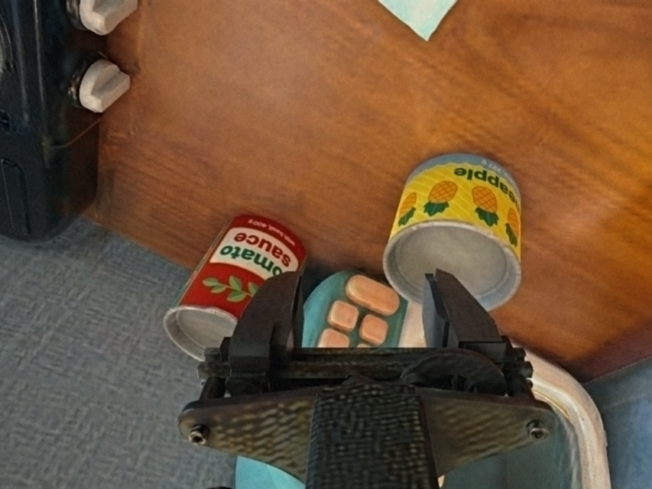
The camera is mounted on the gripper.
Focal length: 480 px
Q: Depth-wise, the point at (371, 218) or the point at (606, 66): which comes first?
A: The point at (606, 66)
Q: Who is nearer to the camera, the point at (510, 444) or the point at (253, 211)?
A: The point at (510, 444)
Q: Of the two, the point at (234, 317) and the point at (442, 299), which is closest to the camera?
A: The point at (442, 299)
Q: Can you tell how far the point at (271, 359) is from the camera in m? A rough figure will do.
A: About 0.14 meters
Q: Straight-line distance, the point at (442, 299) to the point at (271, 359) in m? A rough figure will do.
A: About 0.06 meters
